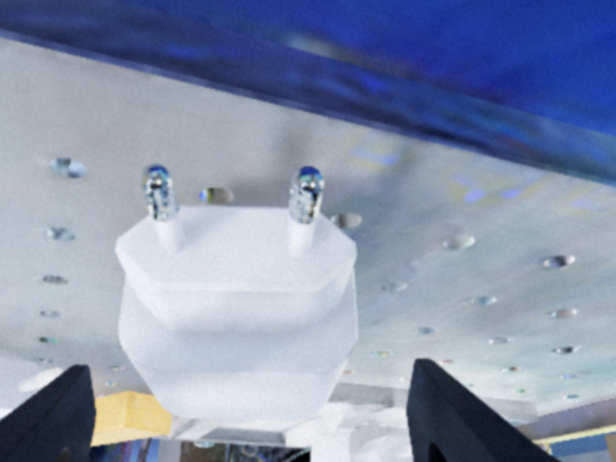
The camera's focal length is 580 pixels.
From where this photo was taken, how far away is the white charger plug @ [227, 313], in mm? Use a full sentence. The depth of the white charger plug @ [227, 313] is 90mm.
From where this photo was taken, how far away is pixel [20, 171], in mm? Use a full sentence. The depth of pixel [20, 171] is 92mm.
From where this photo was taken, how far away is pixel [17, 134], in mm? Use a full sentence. The depth of pixel [17, 134] is 83mm.
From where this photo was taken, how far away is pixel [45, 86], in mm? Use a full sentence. The depth of pixel [45, 86] is 74mm.
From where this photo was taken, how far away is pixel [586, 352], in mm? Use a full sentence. The depth of pixel [586, 352] is 189mm.
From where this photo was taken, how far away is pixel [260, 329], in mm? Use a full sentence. The depth of pixel [260, 329] is 96mm.
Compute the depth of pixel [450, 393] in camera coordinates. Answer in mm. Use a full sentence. Pixel [450, 393] appears at a camera distance of 95mm.
